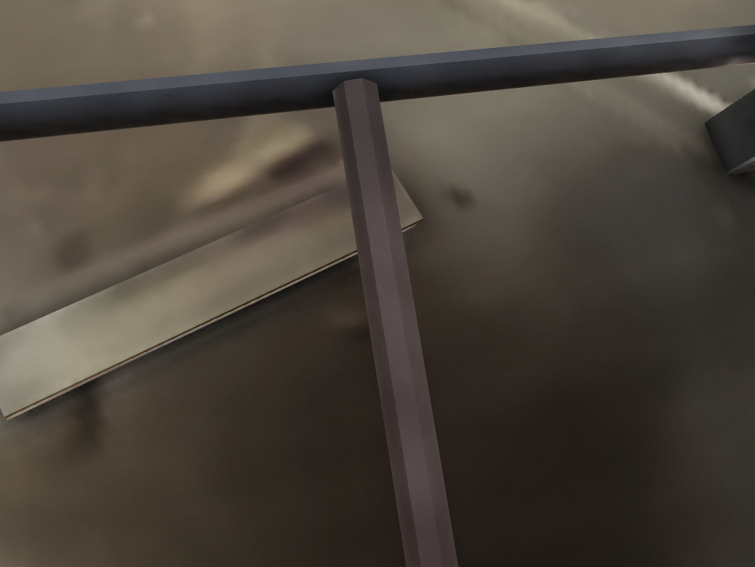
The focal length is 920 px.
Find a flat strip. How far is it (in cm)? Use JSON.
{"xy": [191, 288], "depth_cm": 22.3}
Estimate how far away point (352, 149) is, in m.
0.15
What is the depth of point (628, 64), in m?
0.19
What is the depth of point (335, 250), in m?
0.23
